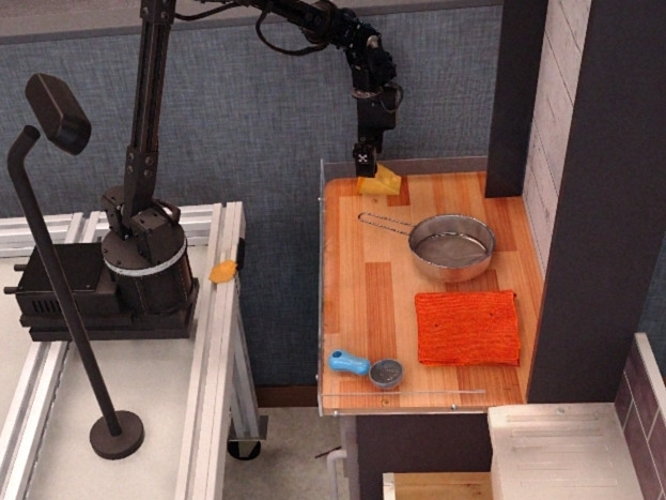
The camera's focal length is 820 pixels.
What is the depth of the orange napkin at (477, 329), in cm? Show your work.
Physical size: about 10.6 cm
Endpoints: (418, 331), (518, 328)
Size in pixels = sqrt((518 - 418)^2 + (331 - 328)^2) = 100 px
Depth = focal length * physical size / size in pixels = 820 * 10.6 / 100 = 86.9 cm
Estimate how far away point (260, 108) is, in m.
1.138
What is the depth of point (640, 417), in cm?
73.3
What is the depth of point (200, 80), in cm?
111.5
